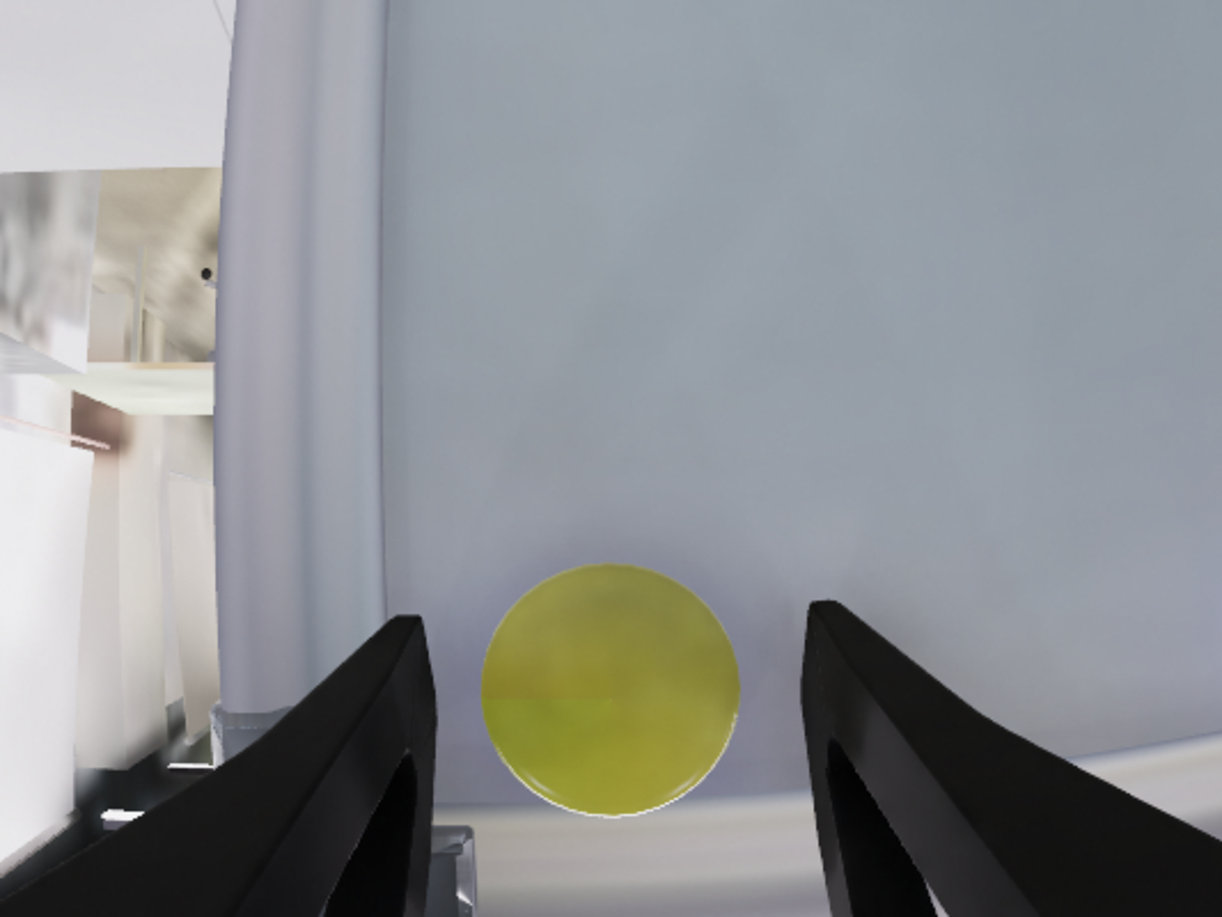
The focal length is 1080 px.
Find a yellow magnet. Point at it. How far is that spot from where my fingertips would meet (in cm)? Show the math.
Where the fingertips would meet: at (617, 654), depth ≈ 11.3 cm
Yellow magnet: at (654, 679), depth ≈ 10.8 cm
Ahead = object depth − fingertip depth = 10.8 − 11.3 = -0.5 cm
Right of the fingertips ≈ 0.4 cm
Down from the fingertips ≈ 0.1 cm
Straight-line distance = √(ahead² + right² + down²) = √((-0.5)² + 0.4² + 0.1²) = 0.6 cm
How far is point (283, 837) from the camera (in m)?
0.062
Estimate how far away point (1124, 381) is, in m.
0.122
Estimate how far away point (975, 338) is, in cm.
12.3
